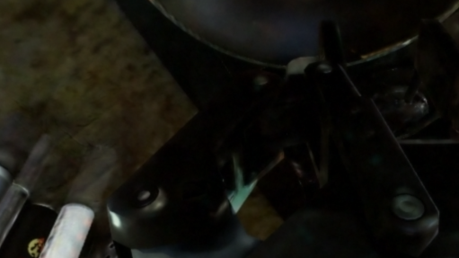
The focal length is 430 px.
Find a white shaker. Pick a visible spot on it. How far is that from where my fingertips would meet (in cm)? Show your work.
Where the fingertips would meet: pixel (374, 42), depth: about 17.2 cm
White shaker: pixel (58, 241), depth: about 47.4 cm
Forward = object depth - fingertip depth = 47.4 - 17.2 = 30.2 cm
Right of the fingertips: about -28.9 cm
Down from the fingertips: about 20.1 cm
Straight-line distance = sqrt(forward^2 + right^2 + down^2) = sqrt(30.2^2 + (-28.9)^2 + 20.1^2) = 46.4 cm
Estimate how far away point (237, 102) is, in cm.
11.1
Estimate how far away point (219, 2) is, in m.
0.264
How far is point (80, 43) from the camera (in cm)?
37.2
